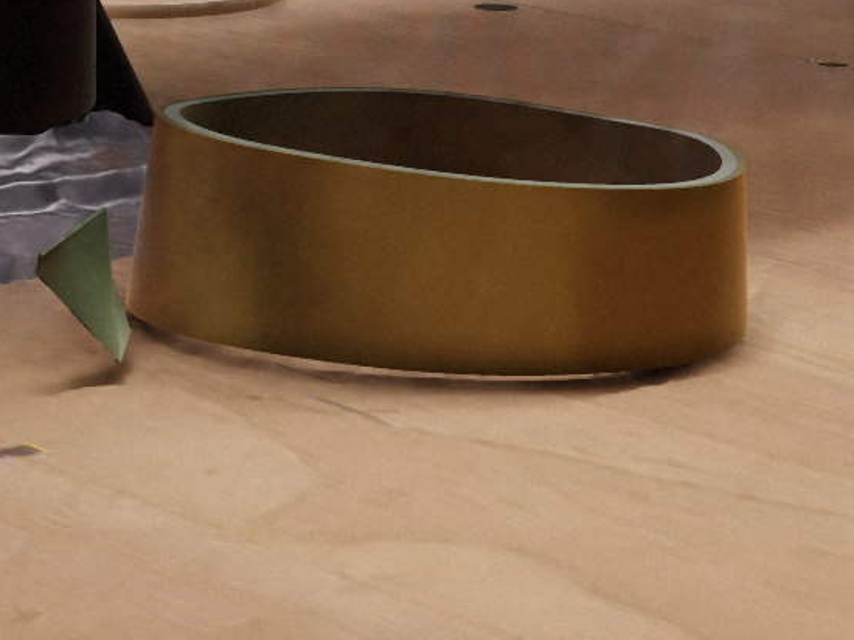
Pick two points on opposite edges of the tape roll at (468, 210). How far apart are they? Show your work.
Actual size: about 8.2 cm
Edges: (141, 205), (746, 260)
Size in the image = sqrt((746 - 141)^2 + (260 - 205)^2) = 607 px
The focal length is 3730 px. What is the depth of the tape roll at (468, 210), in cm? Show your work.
Distance = focal length * actual size / size in the image = 3730 * 8.2 / 607 = 50.4 cm
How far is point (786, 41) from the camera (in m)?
0.775
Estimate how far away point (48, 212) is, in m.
0.583
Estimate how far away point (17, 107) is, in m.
0.597
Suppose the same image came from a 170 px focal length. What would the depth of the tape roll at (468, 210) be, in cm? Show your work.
Distance = focal length * actual size / size in the image = 170 * 8.2 / 607 = 2.3 cm
